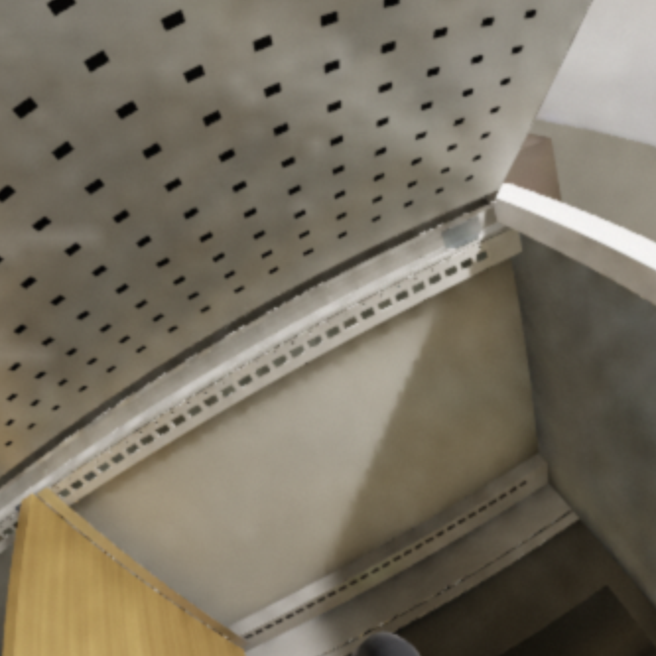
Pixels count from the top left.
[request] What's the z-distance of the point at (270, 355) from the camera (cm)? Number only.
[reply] 60.7
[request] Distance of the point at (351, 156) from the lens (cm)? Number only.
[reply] 37.3
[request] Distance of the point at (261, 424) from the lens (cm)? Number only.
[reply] 68.6
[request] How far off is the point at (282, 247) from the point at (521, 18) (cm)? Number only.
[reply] 28.0
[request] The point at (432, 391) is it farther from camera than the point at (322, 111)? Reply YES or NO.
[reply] YES
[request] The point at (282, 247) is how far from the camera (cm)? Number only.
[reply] 45.2
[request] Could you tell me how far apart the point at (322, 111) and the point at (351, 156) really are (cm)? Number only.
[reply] 7.0
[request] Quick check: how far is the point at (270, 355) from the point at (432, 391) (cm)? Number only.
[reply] 28.9
